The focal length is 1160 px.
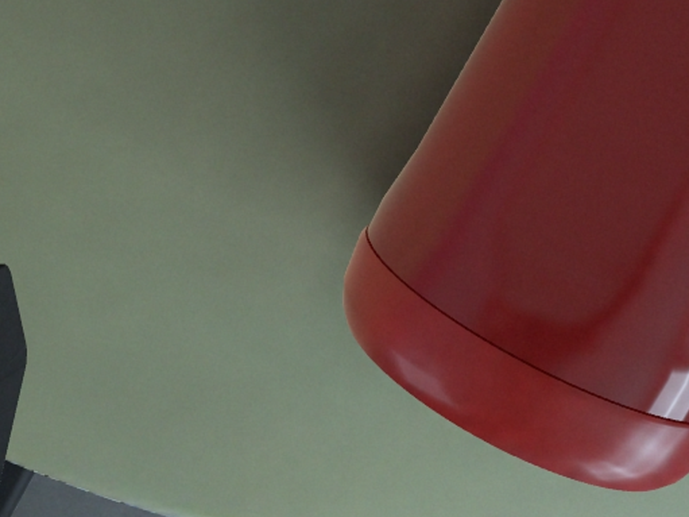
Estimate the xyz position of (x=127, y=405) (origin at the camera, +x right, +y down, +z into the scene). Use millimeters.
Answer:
(-56, 38, 300)

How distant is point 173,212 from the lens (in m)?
0.277

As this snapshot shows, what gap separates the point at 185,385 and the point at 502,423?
0.370 feet

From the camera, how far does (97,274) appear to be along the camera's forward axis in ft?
0.925

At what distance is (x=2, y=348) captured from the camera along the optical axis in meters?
0.139

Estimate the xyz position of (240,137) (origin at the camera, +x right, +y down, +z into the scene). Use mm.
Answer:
(-24, -28, 271)

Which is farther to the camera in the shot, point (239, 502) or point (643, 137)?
point (239, 502)

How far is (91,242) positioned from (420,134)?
82 mm

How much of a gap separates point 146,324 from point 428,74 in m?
0.093

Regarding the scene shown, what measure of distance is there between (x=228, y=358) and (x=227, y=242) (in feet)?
0.109

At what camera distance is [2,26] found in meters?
0.252

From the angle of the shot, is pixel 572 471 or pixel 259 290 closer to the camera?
pixel 572 471

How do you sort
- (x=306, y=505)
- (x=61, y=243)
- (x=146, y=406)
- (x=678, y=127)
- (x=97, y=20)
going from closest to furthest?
(x=678, y=127) < (x=97, y=20) < (x=61, y=243) < (x=146, y=406) < (x=306, y=505)

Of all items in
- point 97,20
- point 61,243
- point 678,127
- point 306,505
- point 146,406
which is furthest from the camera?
point 306,505

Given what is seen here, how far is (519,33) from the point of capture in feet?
0.706

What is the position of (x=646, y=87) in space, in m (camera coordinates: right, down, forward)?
(0.053, -0.030, 0.201)

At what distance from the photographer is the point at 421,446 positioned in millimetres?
319

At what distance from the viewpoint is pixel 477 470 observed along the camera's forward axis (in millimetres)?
326

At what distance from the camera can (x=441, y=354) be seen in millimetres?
214

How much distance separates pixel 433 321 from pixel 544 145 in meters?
0.038

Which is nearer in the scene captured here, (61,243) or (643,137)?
(643,137)

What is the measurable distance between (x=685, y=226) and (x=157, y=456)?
6.46 inches

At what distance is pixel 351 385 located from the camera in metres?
0.307
